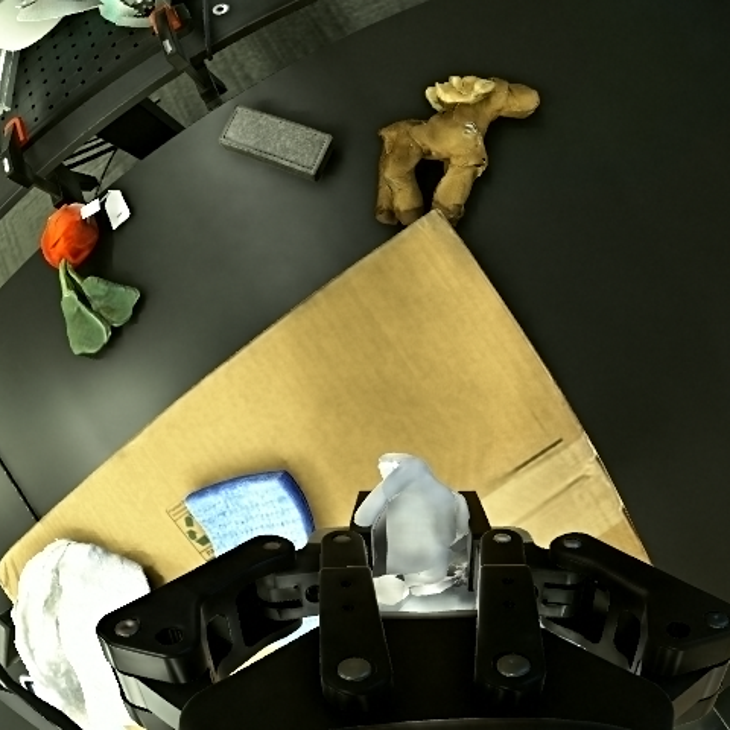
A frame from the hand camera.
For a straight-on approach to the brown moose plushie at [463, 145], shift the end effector 2 in right and 10 in up.
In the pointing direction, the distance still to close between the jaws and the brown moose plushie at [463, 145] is 13 in.
